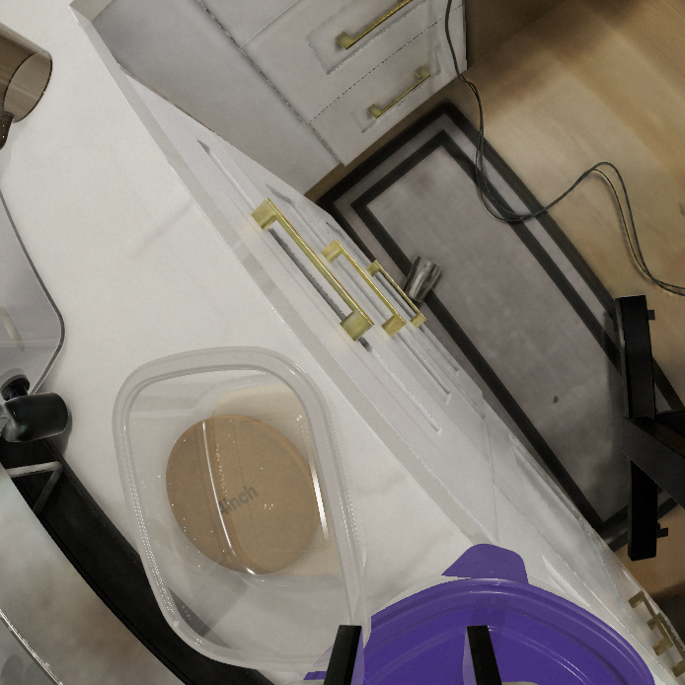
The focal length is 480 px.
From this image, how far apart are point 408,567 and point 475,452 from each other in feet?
0.76

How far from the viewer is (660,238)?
101.3 centimetres

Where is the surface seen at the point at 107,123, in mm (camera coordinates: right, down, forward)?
(-177, -154, 300)

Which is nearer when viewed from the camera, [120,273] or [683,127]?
[120,273]

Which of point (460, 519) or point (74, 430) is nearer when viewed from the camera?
point (460, 519)

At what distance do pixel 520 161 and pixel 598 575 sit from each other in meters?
0.96

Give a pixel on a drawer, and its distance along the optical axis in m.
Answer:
(302, 42), 0.606 m

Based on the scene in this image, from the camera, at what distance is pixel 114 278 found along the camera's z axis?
0.981 ft

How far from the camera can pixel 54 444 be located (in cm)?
32.0

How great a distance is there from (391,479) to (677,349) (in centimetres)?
111.4

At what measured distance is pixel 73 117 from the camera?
310mm

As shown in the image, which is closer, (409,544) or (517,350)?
(409,544)

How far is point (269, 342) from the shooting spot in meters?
0.27

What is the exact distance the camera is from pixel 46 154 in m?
0.32

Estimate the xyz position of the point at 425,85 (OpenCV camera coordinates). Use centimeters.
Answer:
(17.2, -56.8, 95.1)

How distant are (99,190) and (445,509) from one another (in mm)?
308

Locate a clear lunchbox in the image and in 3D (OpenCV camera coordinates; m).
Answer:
[202,424], at (-0.081, 0.047, 0.268)

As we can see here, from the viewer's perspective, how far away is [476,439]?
1.851 feet

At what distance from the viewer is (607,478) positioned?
3.501 feet
